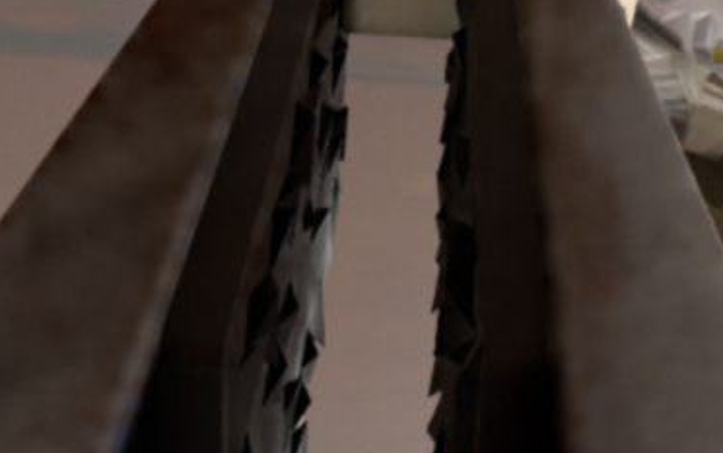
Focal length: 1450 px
Let me know the depth of the point at [706, 37]. (in mm) Answer: 189 millimeters.
Between the point at [690, 154] and the point at [622, 96], what's the distance (mm)? Answer: 170 millimeters.
Estimate the distance between the camera and the point at [319, 207]. (in mm) Answer: 81 millimeters.
Which is closer: the point at [675, 286], the point at [690, 154]? Answer: The point at [675, 286].
For this image, determine the depth of the point at [702, 288]. (in mm) Answer: 46 millimeters.
distance the point at [572, 61] and the point at [675, 286]
(in mm) Answer: 19 millimeters.
Any idea how far the point at [319, 207] is from the point at [706, 37] (mm)? Answer: 121 millimeters.
What's the z-distance of the point at [622, 96] from the camera (mm)? Answer: 60 millimeters.
